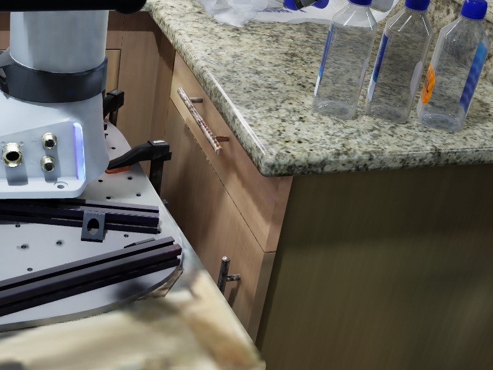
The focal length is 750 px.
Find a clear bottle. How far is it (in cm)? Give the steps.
Pixel: (356, 31)
Edges: (331, 115), (359, 4)
Size in pixels = sqrt((359 - 331)^2 + (115 - 4)^2) = 114 px
Physical size ≈ 15.6 cm
Distance = focal length * physical size / size in pixels = 750 * 15.6 / 114 = 102.6 cm
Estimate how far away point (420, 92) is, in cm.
115.1
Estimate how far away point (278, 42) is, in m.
1.270
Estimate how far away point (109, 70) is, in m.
1.455
